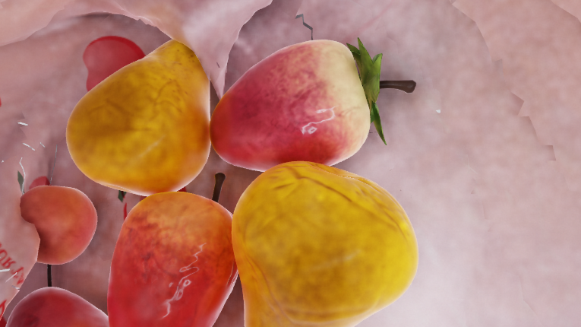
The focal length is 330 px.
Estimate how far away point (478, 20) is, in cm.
9.9
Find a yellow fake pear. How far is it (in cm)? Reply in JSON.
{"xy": [143, 117], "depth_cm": 13.3}
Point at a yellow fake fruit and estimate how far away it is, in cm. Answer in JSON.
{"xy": [293, 270], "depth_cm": 9.2}
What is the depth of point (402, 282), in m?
0.10
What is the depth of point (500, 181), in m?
0.11
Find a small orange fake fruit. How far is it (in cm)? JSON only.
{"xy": [64, 206], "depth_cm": 15.5}
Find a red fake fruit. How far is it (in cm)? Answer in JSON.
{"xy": [191, 233], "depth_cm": 12.2}
